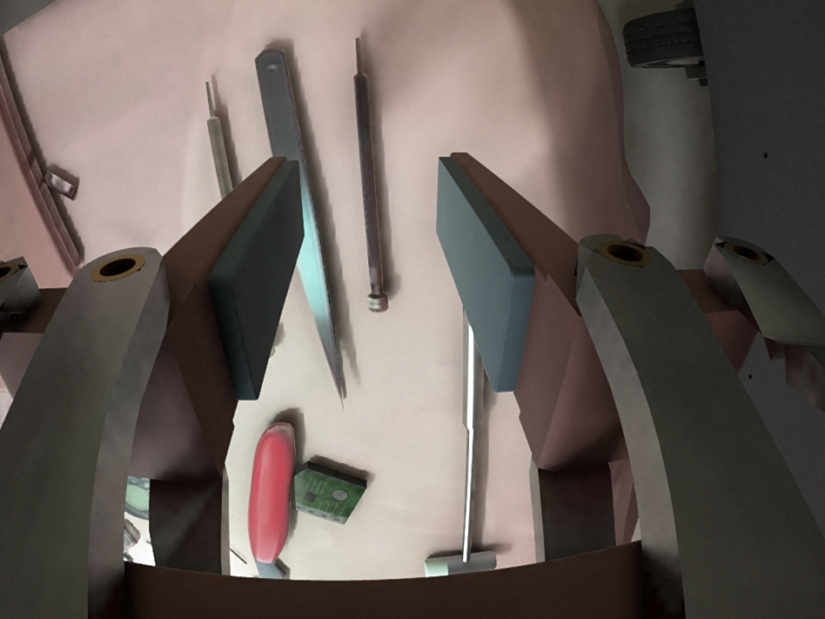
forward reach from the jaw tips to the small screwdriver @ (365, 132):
2.7 centimeters
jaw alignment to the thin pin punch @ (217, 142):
Left: 4.4 centimeters; up: 1.1 centimeters
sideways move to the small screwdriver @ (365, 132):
Left: 0.1 centimeters
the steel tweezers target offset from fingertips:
Left: 2.6 centimeters; up: 2.2 centimeters; forward: 3.0 centimeters
